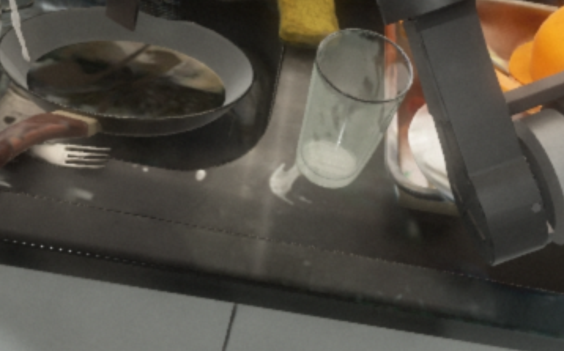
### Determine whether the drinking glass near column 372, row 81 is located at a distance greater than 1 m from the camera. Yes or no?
No

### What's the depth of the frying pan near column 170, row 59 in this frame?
Estimated at 0.791 m.

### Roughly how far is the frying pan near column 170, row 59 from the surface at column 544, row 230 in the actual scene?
Approximately 0.585 m.

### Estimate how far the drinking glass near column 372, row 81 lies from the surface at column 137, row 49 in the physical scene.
0.399 m or so.

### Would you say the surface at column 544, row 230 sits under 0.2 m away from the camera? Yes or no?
No

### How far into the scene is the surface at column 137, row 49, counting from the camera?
About 0.794 m from the camera.

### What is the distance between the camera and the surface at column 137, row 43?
0.809 m.

